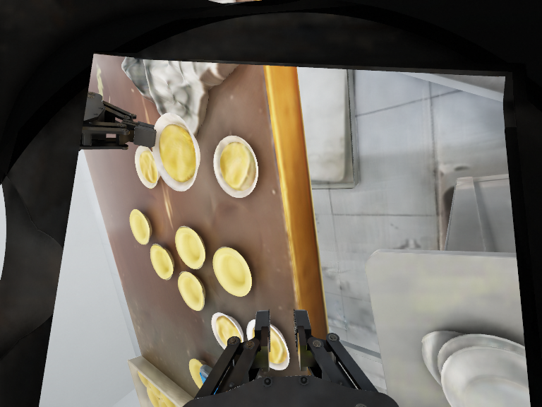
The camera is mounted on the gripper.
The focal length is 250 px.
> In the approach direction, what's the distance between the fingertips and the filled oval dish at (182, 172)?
101 mm
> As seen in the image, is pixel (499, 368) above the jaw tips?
no
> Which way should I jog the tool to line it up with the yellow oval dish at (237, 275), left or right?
left
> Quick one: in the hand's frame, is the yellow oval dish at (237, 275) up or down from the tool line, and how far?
down: 86 mm
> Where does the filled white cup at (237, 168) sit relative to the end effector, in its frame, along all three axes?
left: 48 mm, up: 78 mm, forward: 160 mm
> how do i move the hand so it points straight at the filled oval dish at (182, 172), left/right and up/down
left: 95 mm, up: 82 mm
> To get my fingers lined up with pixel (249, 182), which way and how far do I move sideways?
left: 33 mm
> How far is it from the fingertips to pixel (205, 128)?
263 mm
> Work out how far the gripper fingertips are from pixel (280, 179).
153 mm
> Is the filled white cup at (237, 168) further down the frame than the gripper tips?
no
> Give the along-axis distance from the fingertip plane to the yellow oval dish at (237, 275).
182 mm
